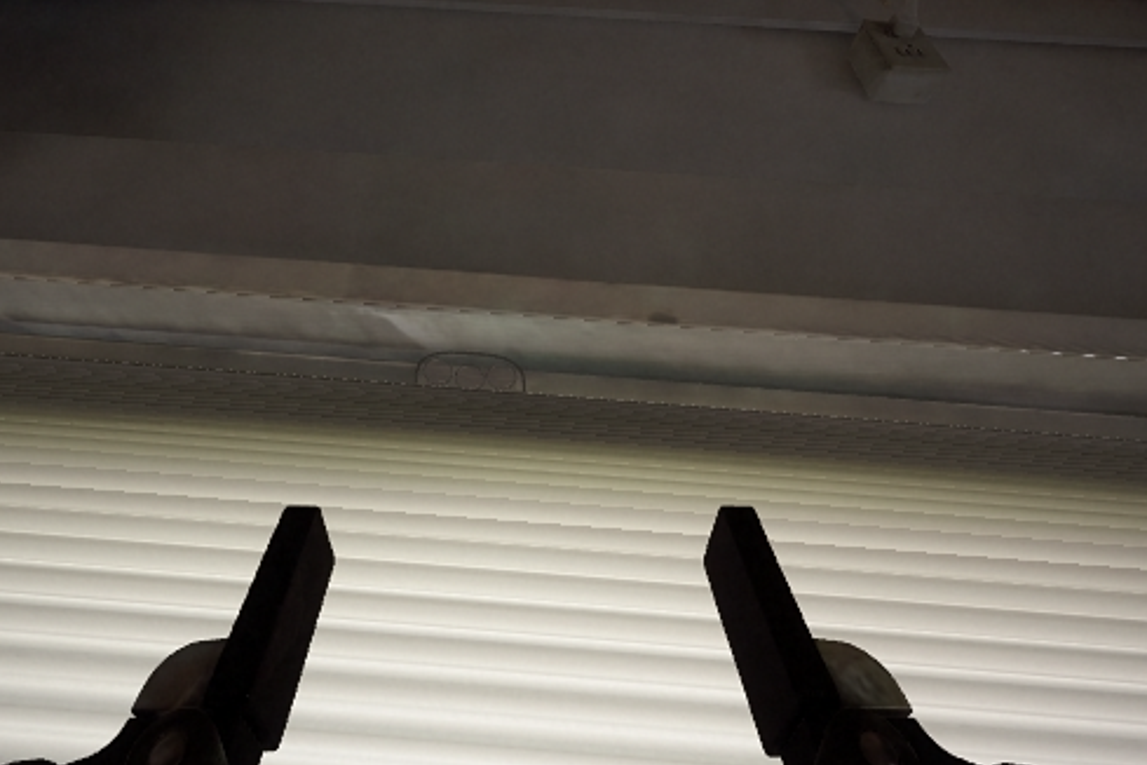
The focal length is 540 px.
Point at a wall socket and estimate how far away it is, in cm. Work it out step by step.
Pixel: (904, 78)
Opposite edges: (894, 103), (902, 37)
Apparent size = sqrt((902 - 894)**2 + (103 - 37)**2) = 66 px
True size ~ 7.6 cm
Depth = focal length * true size / apparent size = 540 * 7.6 / 66 = 62.2 cm
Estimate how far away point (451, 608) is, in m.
0.21
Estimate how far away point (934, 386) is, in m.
0.28
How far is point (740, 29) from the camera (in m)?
0.72
